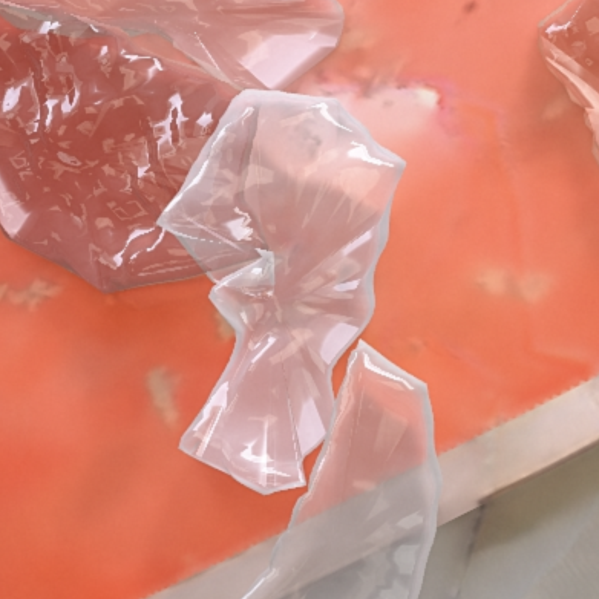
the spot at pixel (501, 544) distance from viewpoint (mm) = 1106
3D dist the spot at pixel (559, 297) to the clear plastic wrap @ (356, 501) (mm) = 185
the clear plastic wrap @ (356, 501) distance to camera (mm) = 1085
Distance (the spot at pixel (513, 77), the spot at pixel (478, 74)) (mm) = 22
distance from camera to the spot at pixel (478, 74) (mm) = 1236
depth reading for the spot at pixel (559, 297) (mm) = 1167
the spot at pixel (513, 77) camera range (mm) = 1233
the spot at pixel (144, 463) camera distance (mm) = 1142
